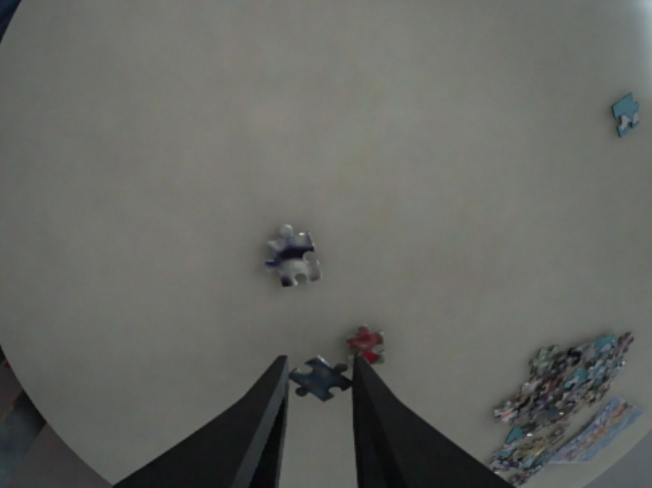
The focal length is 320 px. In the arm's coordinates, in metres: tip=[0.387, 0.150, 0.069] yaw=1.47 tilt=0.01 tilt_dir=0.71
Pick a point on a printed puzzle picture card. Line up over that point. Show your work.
Printed puzzle picture card: at (619, 408)
Spot straight below the gripper: (321, 325)
Offset right in the image ≈ 0.289 m
Offset up in the image ≈ -0.125 m
Image right, in the arm's axes = (cos(yaw), sin(yaw)) = (cos(1.47), sin(1.47)) = (0.101, 0.995)
Image up, in the arm's axes = (-sin(yaw), cos(yaw)) = (-0.995, 0.101)
Move = offset right × image right + offset up × image up = 0.289 × (0.101, 0.995) + (-0.125) × (-0.995, 0.101) = (0.154, 0.275) m
Target = tip + move = (0.387, 0.150) + (0.154, 0.275) = (0.541, 0.425) m
Distance to move = √(0.154² + 0.275²) = 0.315 m
Lined up already (within 0.02 m)? 0.315 ≥ 0.02, so no
